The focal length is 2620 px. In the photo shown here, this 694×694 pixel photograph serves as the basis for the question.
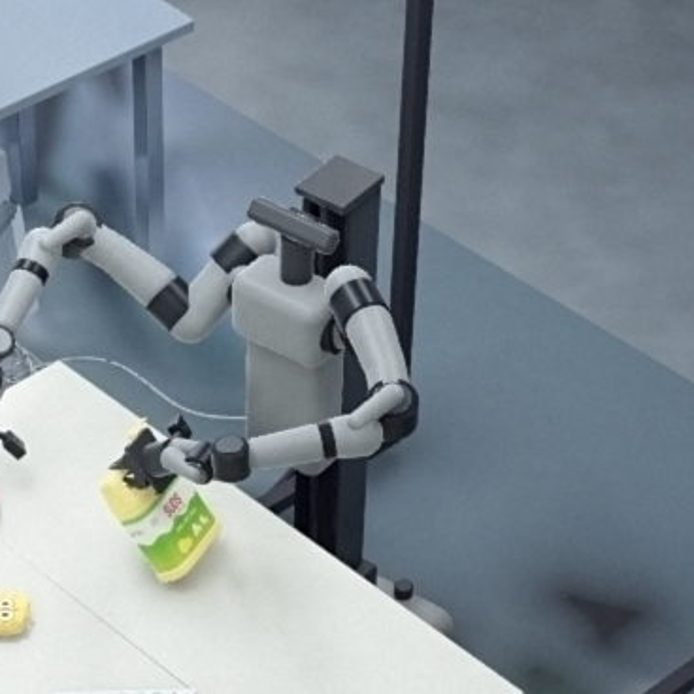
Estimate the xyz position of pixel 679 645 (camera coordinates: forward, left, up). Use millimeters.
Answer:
(5467, -693, -623)

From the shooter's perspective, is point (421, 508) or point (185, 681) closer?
point (185, 681)

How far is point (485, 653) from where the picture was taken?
543.0cm

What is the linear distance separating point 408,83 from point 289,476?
1007mm

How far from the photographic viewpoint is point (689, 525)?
18.893ft

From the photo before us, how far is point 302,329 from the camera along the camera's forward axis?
457.7cm

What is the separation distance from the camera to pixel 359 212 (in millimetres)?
4622

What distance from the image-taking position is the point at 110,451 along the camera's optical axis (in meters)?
4.750

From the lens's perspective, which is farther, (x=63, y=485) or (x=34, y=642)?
(x=63, y=485)

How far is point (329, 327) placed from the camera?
457.8 cm

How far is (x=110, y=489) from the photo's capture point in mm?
4400

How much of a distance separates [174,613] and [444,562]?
1308 mm

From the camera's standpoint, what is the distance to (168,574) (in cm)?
445.4

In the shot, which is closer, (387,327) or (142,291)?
(387,327)

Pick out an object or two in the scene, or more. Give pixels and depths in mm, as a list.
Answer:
- yellow bottle (180,534): 4455 mm

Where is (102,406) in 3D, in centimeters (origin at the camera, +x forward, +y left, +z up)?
(484.8, 45.3, -11.0)

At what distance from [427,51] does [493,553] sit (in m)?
1.133

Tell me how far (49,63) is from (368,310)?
158.7cm
